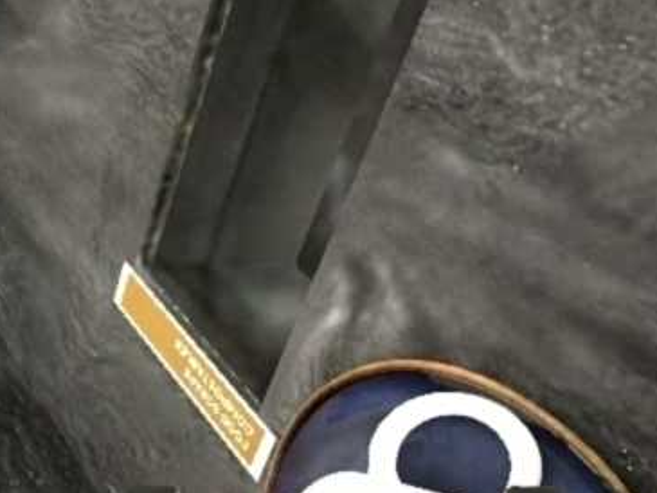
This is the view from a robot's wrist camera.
**What distance separates the spot at column 404, row 137 from the camera?
A: 329 millimetres B: 994 millimetres C: 1730 millimetres D: 572 millimetres**
A

**Depth to the spot at column 463, row 434, please.
A: 51 millimetres B: 167 millimetres C: 302 millimetres D: 92 millimetres**
C

**Out of the spot at column 29, row 240 and the spot at column 639, row 220, which is closer in?
A: the spot at column 639, row 220 B: the spot at column 29, row 240**
A

**Order the spot at column 364, row 112 and the spot at column 447, row 71 by distance to the camera: which is closest?
A: the spot at column 447, row 71 B: the spot at column 364, row 112**
A

**What's the distance from my viewpoint to the spot at column 81, row 94?
A: 537 millimetres B: 60 millimetres C: 258 millimetres D: 124 millimetres**
A

